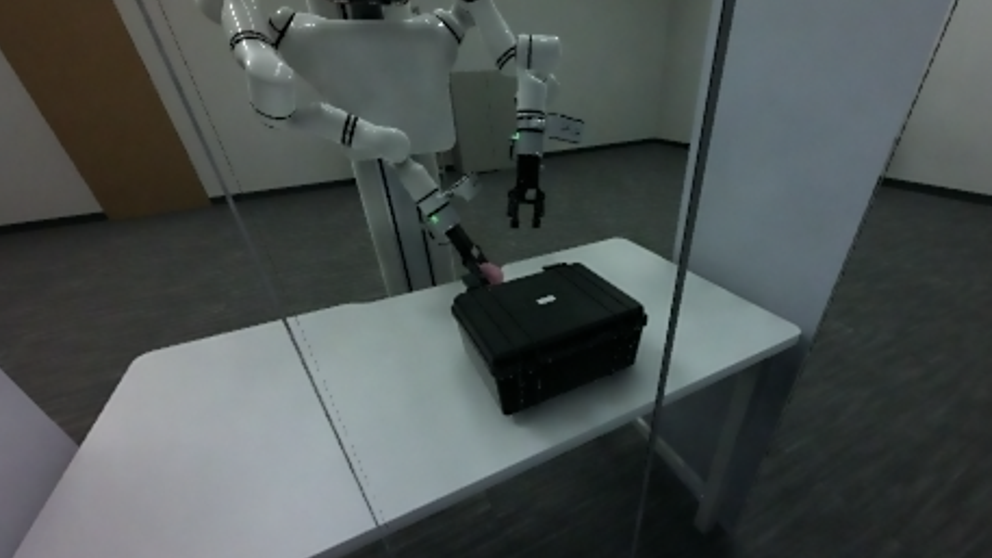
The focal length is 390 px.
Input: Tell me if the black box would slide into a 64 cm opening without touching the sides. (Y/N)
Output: Y.
